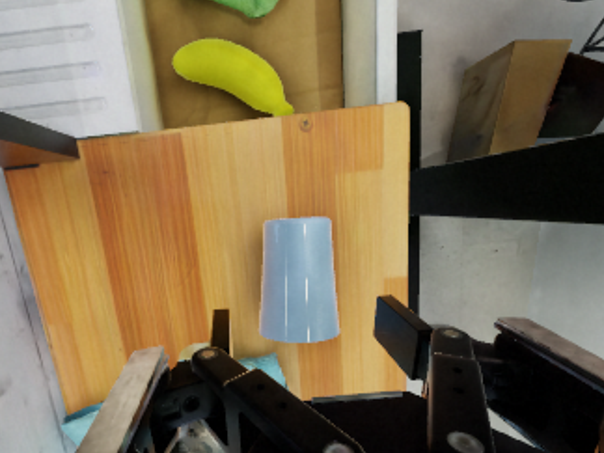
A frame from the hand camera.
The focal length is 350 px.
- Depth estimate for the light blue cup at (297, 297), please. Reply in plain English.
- Roughly 185 millimetres.
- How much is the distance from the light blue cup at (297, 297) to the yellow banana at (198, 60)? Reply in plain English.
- That's roughly 193 millimetres.
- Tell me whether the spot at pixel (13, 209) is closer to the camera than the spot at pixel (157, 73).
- yes
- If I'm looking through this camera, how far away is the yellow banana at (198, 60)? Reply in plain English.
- Looks like 273 millimetres.
